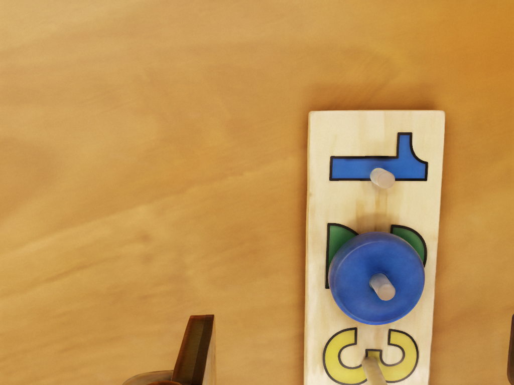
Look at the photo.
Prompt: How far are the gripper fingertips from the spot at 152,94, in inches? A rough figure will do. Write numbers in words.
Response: five inches

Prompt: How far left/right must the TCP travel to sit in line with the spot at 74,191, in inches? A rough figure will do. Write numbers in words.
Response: left by four inches

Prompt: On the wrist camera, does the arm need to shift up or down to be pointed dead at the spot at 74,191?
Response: up

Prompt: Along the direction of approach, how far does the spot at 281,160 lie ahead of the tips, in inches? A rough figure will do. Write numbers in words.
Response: three inches

